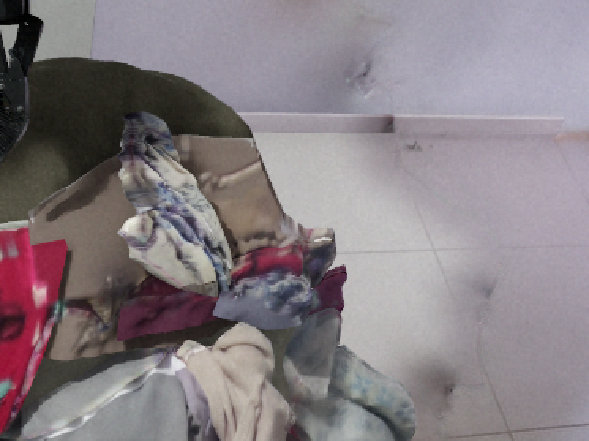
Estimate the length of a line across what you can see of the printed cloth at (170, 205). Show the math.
Physical span ~ 8.9 cm
Edge pixels: (119, 233), (200, 190)
Apparent span = sqrt((200 - 119)**2 + (233 - 190)**2) = 92 px
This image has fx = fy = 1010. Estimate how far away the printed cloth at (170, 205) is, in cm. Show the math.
Depth = focal length * physical span / apparent span = 1010 * 8.9 / 92 = 97.7 cm
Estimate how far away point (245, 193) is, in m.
1.022
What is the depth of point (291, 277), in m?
0.951
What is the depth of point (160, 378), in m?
0.860
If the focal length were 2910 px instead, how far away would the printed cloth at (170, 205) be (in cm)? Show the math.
Depth = focal length * physical span / apparent span = 2910 * 8.9 / 92 = 281.5 cm
